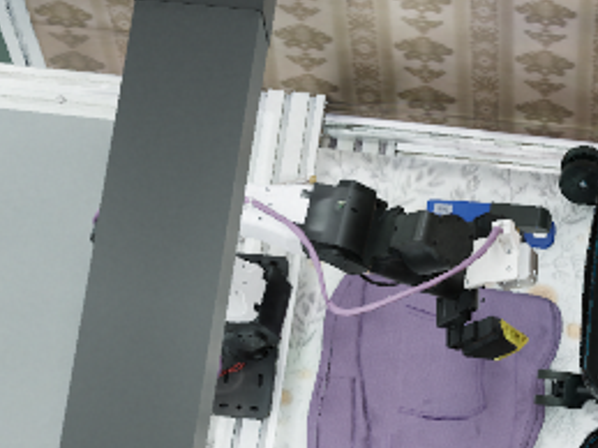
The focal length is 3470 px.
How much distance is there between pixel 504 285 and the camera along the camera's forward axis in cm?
366.1

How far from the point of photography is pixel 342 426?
400.5 centimetres

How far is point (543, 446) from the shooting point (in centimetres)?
398.7

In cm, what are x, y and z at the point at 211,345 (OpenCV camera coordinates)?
(-4.8, 6.7, 191.4)

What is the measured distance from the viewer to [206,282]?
1.918 meters

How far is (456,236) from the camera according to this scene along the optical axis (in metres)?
3.596

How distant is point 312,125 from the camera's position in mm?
4156

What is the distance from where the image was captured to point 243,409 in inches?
157.60

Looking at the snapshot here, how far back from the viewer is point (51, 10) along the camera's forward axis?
13.297ft

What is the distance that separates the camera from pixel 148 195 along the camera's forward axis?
194.0 cm
